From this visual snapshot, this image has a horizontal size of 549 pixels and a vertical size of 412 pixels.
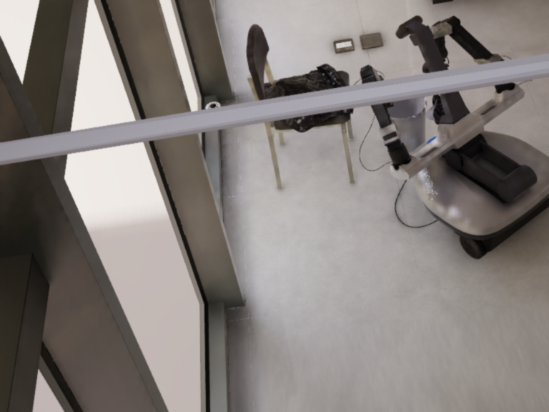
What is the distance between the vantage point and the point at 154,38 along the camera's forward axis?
3.157m

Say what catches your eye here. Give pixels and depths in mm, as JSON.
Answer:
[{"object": "dark chair", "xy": [253, 56], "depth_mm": 4229}]

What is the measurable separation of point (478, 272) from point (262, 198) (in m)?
1.176

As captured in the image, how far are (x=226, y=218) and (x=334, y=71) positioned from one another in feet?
2.991

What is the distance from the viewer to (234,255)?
446.9 cm

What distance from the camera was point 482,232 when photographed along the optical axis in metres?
4.053

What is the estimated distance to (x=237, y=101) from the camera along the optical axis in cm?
527.9

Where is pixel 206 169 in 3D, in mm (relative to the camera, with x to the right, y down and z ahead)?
(-271, -146, 3648)

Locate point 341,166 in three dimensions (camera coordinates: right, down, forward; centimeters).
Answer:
(34.8, -20.7, 478.4)

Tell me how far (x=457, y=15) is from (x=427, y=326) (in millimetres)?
2296

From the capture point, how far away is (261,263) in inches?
173.57

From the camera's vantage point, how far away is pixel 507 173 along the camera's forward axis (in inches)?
165.54

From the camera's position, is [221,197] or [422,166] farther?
[221,197]

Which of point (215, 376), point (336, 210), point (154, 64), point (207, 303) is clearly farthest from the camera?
point (336, 210)

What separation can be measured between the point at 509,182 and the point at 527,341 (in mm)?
692

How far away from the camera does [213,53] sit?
5.054m

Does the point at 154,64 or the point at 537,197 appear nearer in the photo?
the point at 154,64

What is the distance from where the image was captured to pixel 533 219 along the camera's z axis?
433.8 centimetres
